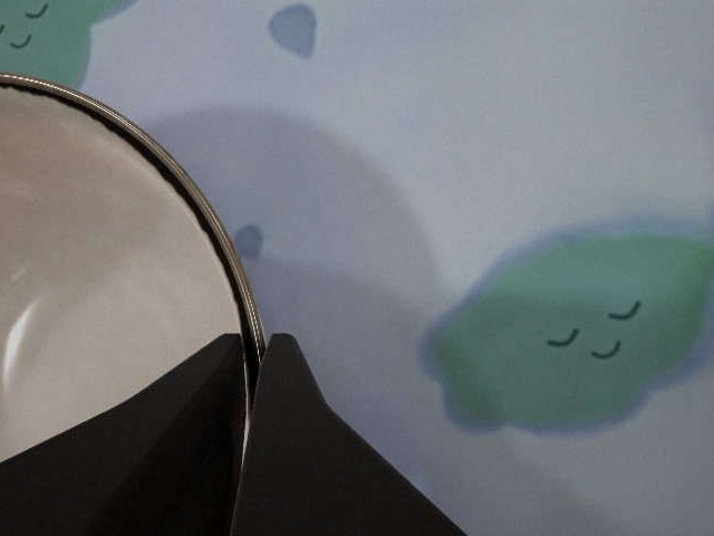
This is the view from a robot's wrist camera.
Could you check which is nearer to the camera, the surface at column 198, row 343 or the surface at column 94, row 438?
The surface at column 94, row 438.

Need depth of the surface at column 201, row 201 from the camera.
Approximately 0.106 m.

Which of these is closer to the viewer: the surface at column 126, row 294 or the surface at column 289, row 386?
The surface at column 289, row 386.

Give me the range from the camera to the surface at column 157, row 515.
Approximately 0.064 m.

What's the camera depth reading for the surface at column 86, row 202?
Approximately 0.152 m.

